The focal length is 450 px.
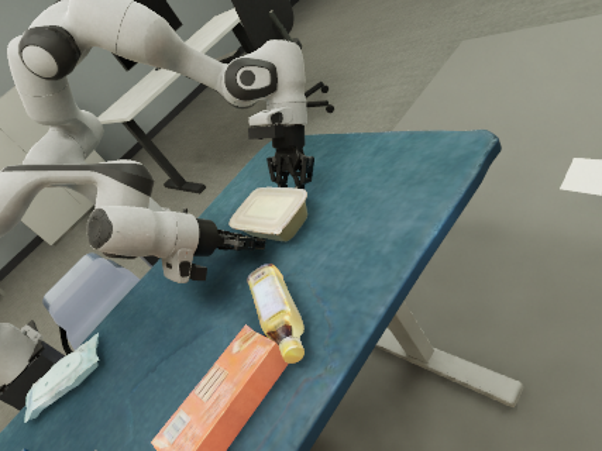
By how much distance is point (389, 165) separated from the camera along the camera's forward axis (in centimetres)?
95.8

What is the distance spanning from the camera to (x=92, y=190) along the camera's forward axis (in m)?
1.18

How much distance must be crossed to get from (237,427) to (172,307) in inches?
15.73

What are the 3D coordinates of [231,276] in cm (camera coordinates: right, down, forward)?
(-15.0, 11.2, 96.3)

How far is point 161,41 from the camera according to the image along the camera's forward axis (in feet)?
2.92

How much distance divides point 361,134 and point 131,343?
727mm

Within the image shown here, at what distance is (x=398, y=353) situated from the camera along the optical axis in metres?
1.48

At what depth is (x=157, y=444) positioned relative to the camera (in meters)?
0.66

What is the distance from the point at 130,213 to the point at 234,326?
0.28 metres

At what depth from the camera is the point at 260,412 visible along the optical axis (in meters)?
0.68

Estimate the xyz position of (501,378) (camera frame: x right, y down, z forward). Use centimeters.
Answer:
(55.4, 42.4, 126.4)

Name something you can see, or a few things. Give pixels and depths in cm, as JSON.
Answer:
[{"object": "orange red box", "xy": [230, 400], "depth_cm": 65.2}, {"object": "yellow bottle", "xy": [279, 305], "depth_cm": 73.0}, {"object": "food container", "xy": [292, 227], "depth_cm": 93.2}]

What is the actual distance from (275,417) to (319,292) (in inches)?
8.88

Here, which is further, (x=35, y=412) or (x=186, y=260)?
(x=35, y=412)

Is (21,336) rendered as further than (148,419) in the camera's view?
Yes

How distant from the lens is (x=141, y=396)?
0.84m

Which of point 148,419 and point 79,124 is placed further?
point 79,124

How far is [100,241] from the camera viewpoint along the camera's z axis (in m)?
0.72
